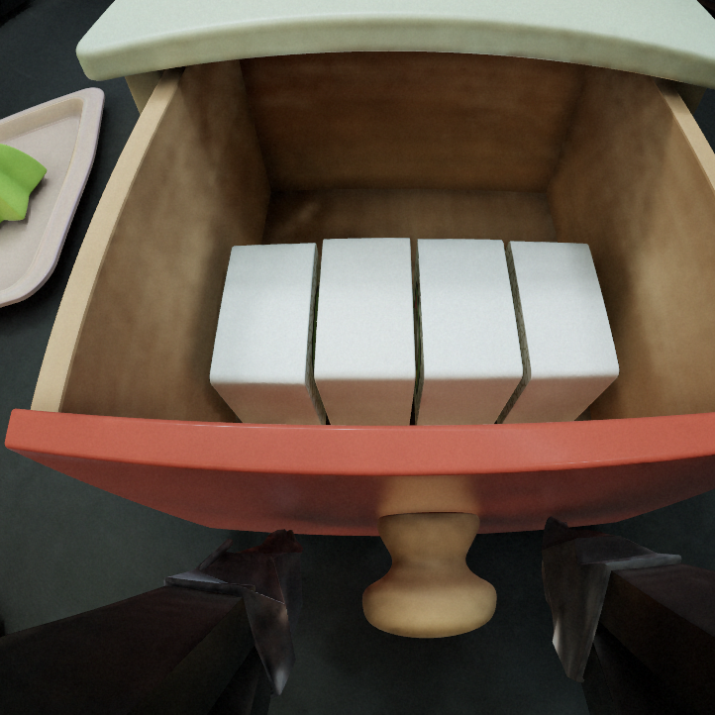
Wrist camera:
range to the white block at [368, 375]: 104 mm
the spot at pixel [503, 554] fingertip range: 55 mm
in-hand camera vertical offset from the gripper's centerline to the white block at [368, 375]: Up 30 mm
the spot at pixel [296, 80] in-plane fingertip correction: Left 34 mm, then up 106 mm
fingertip-to-white block at [368, 375] lateral offset: Left 10 mm
